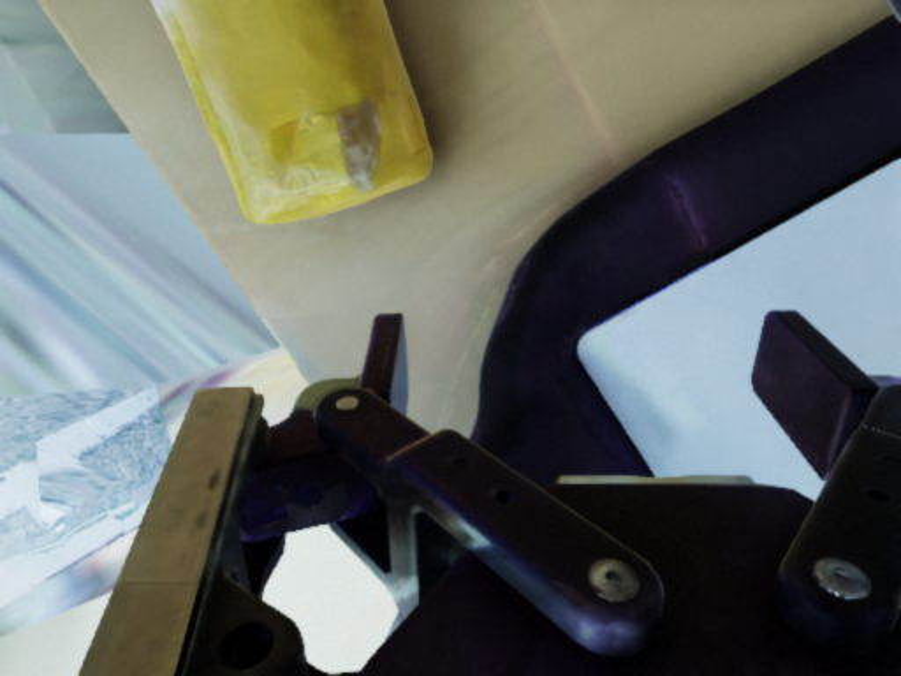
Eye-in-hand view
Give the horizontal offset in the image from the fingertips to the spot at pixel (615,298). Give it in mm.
The lateral move that lines the hand up with the spot at pixel (615,298) is 28 millimeters right.
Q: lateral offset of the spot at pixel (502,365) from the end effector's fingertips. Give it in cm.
The sideways correction needed to align the end effector with the spot at pixel (502,365) is 1.3 centimeters left.
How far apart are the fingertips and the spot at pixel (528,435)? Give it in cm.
From the end effector fingertips to the spot at pixel (528,435) it is 6.8 centimeters.
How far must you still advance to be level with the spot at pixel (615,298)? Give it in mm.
Looking down the gripper's axis, the fingertips are behind the spot at pixel (615,298) by 64 millimeters.
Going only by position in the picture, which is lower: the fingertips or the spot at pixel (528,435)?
In the picture, the spot at pixel (528,435) appears lower than the fingertips.
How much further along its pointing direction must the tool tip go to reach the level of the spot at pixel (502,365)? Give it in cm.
The along-axis distance from the fingertips to the spot at pixel (502,365) works out to 5.2 centimeters.
